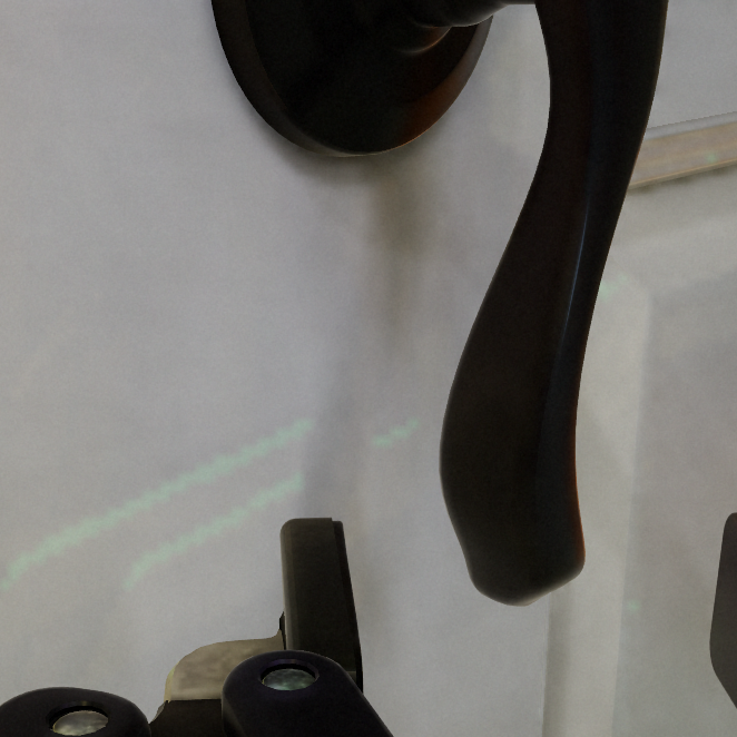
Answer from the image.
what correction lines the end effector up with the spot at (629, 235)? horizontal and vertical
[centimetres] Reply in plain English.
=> I'd say 5.2 cm to the right and 0.8 cm up.
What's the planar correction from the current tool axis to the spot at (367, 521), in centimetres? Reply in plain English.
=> The alignment correction needed for the spot at (367, 521) in gripper coordinates is 1.4 cm to the left and 3.2 cm down.
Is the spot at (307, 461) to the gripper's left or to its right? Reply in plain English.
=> Confirmed: left.
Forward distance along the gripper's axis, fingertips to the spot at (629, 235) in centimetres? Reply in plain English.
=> 16.9 cm more.
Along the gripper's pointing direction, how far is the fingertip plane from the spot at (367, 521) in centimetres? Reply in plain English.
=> 9.2 cm along the approach axis.
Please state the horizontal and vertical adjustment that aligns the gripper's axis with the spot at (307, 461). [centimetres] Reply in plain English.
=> The in-plane displacement from the gripper axis to the spot at (307, 461) amounts to 2.6 cm to the left and 1.5 cm down.
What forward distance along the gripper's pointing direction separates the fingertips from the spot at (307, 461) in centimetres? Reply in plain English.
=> It's 8.0 cm.
